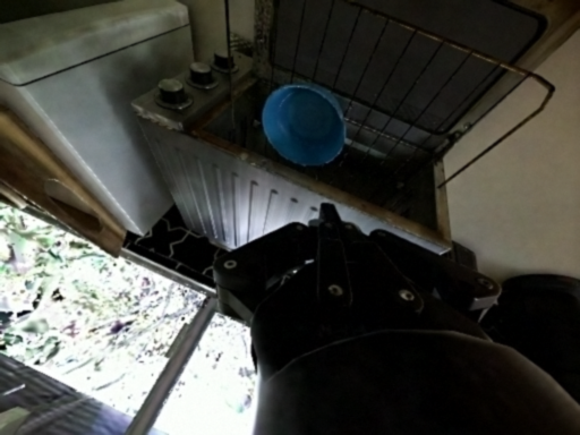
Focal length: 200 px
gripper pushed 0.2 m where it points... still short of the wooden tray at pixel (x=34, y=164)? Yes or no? No
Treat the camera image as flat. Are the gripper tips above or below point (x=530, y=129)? Below
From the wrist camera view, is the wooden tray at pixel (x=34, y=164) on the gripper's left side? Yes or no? Yes
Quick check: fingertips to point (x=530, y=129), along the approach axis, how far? 20.8 cm
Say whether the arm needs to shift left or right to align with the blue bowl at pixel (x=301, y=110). Left
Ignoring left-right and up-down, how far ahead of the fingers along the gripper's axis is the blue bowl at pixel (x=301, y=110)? 17.0 cm
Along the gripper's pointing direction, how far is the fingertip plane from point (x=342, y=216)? 7.8 cm
